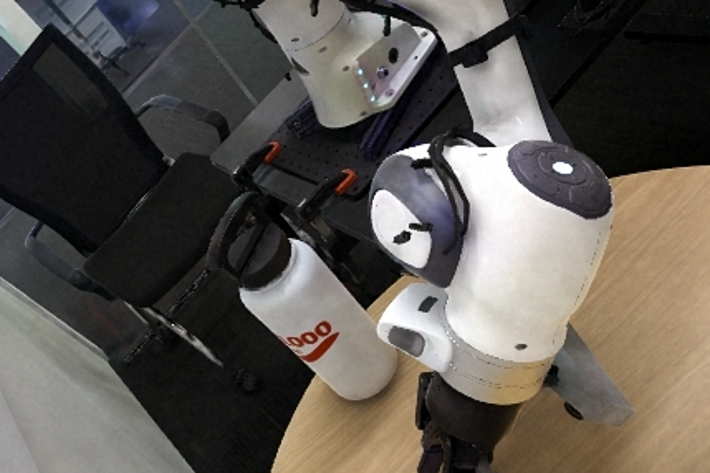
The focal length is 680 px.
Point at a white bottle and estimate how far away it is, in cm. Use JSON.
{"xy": [359, 358], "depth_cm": 74.2}
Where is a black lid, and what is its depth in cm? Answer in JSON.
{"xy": [267, 245], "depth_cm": 66.1}
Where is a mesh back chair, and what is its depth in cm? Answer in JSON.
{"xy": [123, 205], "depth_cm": 207.3}
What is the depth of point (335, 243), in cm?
103.9
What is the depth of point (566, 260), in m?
0.42
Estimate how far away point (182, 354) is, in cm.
217.6
